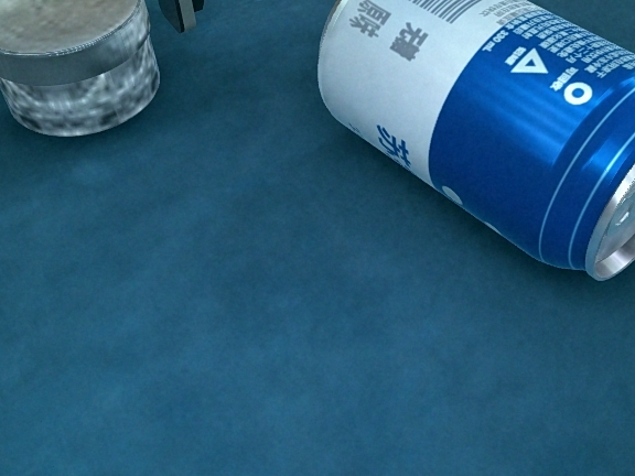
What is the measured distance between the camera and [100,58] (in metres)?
0.27

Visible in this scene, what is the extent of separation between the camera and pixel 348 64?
240 mm

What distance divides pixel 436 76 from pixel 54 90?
0.454 feet

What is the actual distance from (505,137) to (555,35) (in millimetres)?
33

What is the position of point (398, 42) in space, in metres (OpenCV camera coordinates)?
(0.024, -0.057, 0.228)

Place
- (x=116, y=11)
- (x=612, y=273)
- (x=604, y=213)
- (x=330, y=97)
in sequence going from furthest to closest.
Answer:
(x=116, y=11) → (x=330, y=97) → (x=612, y=273) → (x=604, y=213)

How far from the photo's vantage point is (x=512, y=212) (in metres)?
0.21

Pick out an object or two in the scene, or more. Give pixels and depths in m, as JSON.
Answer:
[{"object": "drink can", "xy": [558, 187], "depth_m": 0.198}, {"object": "silver tin", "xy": [117, 85], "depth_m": 0.286}]

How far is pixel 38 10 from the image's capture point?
28.4 cm

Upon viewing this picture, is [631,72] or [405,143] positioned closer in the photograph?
[631,72]

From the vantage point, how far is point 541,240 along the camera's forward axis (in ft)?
0.69

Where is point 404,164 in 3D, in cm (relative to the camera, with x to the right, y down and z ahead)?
(2.8, -2.3, 24.8)

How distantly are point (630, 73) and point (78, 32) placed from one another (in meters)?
0.18

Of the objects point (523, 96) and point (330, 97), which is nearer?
point (523, 96)

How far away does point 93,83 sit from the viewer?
0.28m

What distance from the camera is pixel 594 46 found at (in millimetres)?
208

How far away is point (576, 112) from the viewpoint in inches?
7.72
